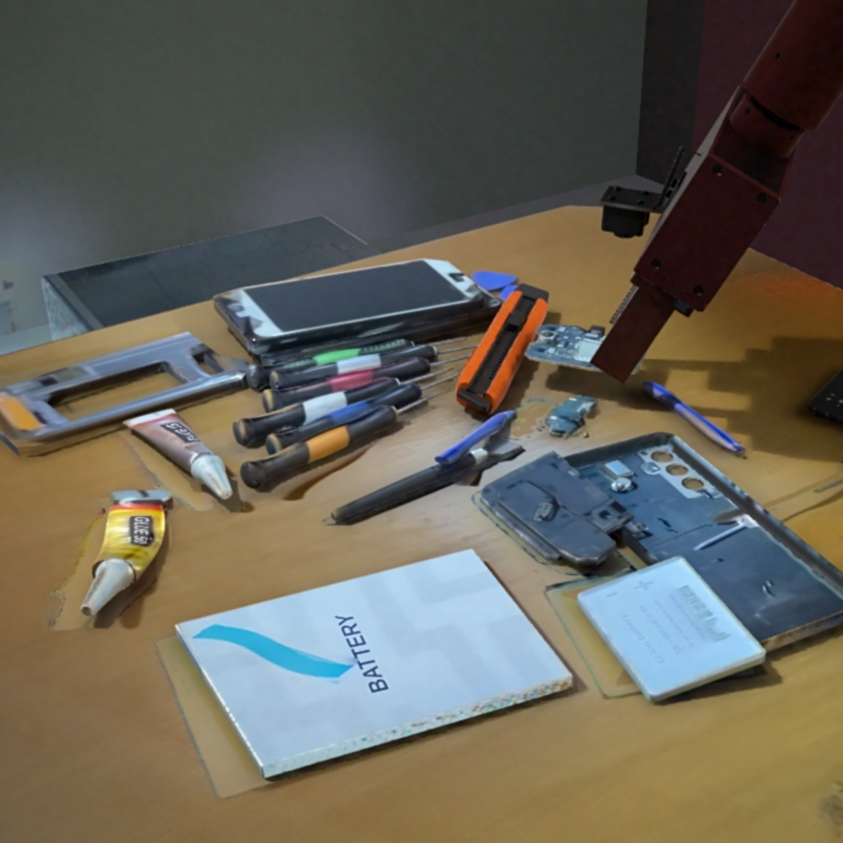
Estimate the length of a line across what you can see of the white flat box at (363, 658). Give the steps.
Real span: about 13.5 cm
Opposite edges: (217, 701), (522, 612)
Span in pixels = sqrt((522 - 217)^2 + (701 - 612)^2) = 318 px
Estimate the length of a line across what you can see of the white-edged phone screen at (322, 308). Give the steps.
Real span: about 16.3 cm
Opposite edges: (227, 325), (475, 283)
Span in pixels = sqrt((475 - 227)^2 + (325 - 283)^2) = 252 px
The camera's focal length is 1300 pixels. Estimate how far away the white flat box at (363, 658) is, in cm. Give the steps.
Depth = focal length * real span / span in pixels = 1300 * 13.5 / 318 = 55.2 cm
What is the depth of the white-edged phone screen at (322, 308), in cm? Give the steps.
Depth = focal length * real span / span in pixels = 1300 * 16.3 / 252 = 84.1 cm
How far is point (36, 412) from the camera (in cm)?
71.9
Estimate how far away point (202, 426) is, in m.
0.724
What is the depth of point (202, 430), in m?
0.720
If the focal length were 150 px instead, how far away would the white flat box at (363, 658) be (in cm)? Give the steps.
Depth = focal length * real span / span in pixels = 150 * 13.5 / 318 = 6.4 cm
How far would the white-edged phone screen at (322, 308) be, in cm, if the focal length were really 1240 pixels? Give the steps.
Depth = focal length * real span / span in pixels = 1240 * 16.3 / 252 = 80.2 cm
